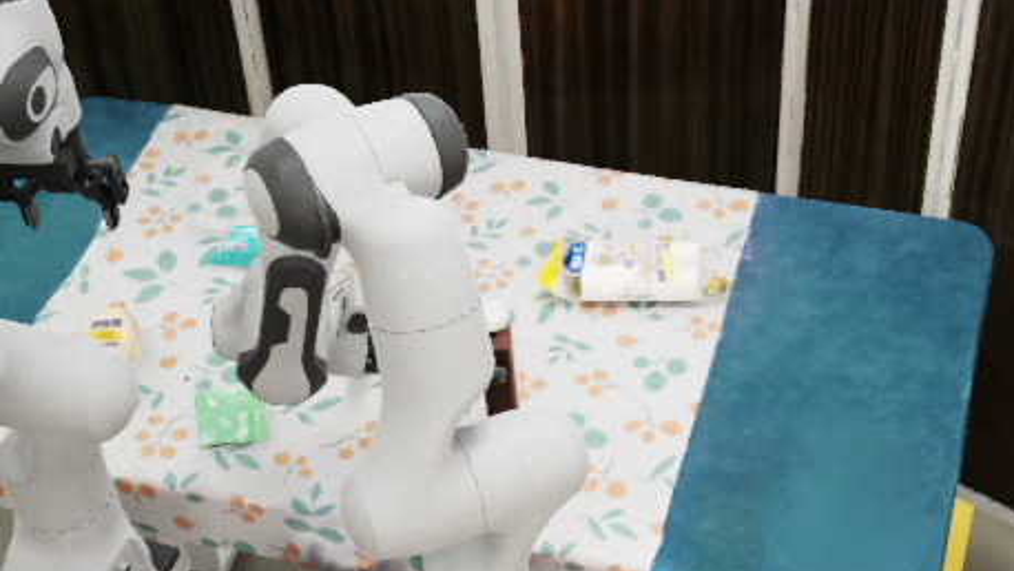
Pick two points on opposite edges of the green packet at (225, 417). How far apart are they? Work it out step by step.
Physical span ~ 8.5 cm
Opposite edges: (197, 421), (265, 412)
Apparent span = sqrt((265 - 197)**2 + (421 - 412)**2) = 69 px
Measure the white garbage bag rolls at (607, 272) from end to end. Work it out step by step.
Physical span ~ 21.7 cm
Opposite edges: (540, 272), (701, 272)
Apparent span = 701 - 540 = 161 px
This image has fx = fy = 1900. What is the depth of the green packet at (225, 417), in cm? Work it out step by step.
Depth = focal length * physical span / apparent span = 1900 * 8.5 / 69 = 234.1 cm
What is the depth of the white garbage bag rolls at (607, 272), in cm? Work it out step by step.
Depth = focal length * physical span / apparent span = 1900 * 21.7 / 161 = 256.1 cm
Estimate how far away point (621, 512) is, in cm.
233.7
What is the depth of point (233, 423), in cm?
240.5
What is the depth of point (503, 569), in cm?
196.1
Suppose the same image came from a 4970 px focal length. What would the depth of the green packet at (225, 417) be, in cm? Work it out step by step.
Depth = focal length * physical span / apparent span = 4970 * 8.5 / 69 = 612.2 cm
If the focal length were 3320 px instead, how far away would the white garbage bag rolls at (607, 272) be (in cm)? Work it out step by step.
Depth = focal length * physical span / apparent span = 3320 * 21.7 / 161 = 447.5 cm
